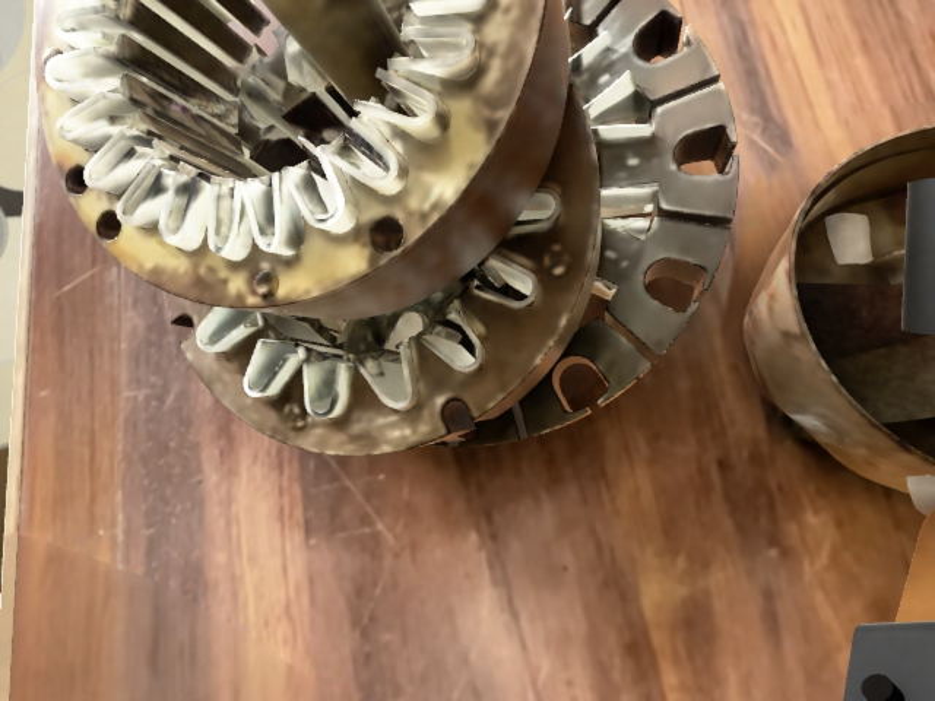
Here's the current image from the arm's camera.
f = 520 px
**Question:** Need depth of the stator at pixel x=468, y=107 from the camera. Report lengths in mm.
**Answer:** ~73 millimetres

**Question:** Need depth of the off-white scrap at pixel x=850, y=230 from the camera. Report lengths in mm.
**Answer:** ~158 millimetres

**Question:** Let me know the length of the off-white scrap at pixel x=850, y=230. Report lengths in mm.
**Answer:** ~16 millimetres

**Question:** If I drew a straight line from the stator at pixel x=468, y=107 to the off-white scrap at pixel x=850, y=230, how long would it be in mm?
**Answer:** ~144 millimetres

